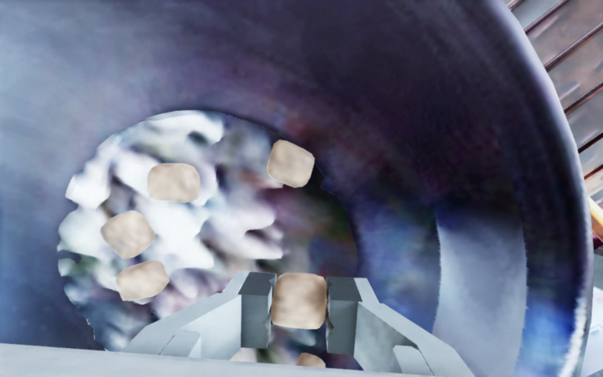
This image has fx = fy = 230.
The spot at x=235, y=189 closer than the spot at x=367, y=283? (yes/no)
no
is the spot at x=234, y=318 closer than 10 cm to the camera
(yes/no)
yes
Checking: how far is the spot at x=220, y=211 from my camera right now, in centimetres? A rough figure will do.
roughly 11 cm
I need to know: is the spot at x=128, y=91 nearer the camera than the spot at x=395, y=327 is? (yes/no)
no
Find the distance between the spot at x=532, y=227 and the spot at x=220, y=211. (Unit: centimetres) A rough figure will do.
roughly 12 cm
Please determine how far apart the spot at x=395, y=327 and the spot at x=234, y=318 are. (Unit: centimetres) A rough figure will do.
roughly 4 cm
